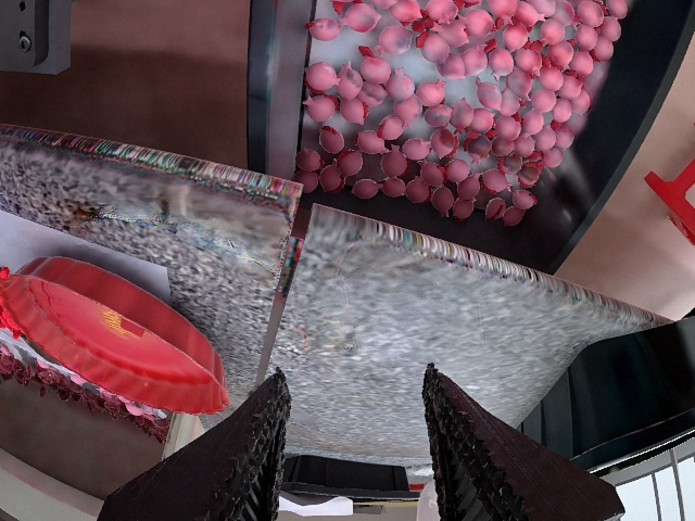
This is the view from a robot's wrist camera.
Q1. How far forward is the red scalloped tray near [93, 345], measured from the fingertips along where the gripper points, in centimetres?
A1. 16.0

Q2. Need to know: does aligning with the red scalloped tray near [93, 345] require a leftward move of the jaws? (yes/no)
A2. Yes.

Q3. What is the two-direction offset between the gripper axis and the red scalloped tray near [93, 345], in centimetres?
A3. left by 30.9 and down by 14.1

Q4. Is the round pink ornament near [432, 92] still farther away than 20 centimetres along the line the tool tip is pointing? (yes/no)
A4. Yes.

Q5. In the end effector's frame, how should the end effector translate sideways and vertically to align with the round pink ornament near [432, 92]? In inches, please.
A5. right by 3.5 and up by 4.5

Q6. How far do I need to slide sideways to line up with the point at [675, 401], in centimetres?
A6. right by 30.4

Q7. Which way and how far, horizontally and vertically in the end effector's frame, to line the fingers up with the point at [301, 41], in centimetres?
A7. left by 5.0 and up by 16.5

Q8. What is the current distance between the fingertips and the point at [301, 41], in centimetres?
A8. 32.1

